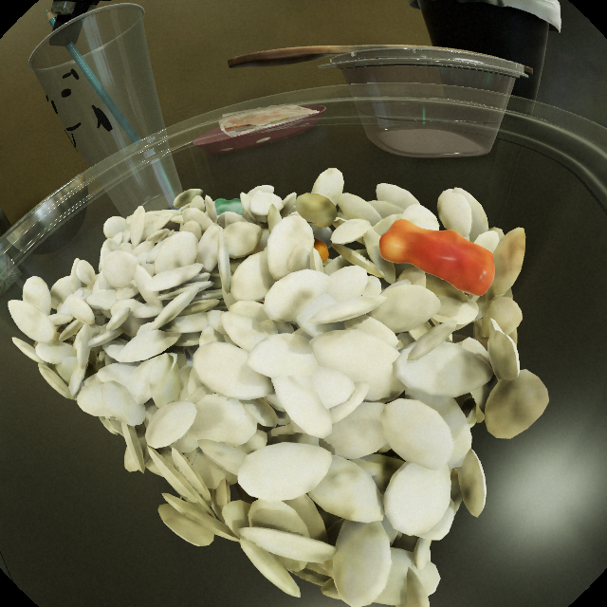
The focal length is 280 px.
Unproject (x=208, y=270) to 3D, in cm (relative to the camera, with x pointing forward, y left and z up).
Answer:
(8.2, 2.9, 1.0)

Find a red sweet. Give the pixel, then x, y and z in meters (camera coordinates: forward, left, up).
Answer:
(477,266), at (0.050, -0.036, 0.008)

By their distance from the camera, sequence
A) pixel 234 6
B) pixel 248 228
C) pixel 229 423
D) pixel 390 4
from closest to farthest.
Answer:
pixel 229 423 < pixel 248 228 < pixel 234 6 < pixel 390 4

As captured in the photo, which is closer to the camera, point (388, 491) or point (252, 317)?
point (388, 491)

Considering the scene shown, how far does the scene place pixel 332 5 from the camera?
1.259ft

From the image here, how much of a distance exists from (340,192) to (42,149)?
1.948ft

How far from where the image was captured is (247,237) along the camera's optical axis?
79mm

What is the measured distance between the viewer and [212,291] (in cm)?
8.3

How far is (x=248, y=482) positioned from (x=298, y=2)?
30.23 inches

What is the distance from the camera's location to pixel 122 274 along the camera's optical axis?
2.84 inches

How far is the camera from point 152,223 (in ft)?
0.304

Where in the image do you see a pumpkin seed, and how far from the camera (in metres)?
(460, 375), 0.040 metres

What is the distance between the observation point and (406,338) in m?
0.063

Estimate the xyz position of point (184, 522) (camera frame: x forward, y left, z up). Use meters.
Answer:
(0.034, 0.020, -0.037)

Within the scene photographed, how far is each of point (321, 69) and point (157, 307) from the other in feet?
2.319

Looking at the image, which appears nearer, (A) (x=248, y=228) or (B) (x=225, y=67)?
(A) (x=248, y=228)

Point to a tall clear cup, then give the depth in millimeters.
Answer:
(96,99), 109 millimeters

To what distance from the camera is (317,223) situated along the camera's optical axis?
0.078 m

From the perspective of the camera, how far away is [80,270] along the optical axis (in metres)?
0.081
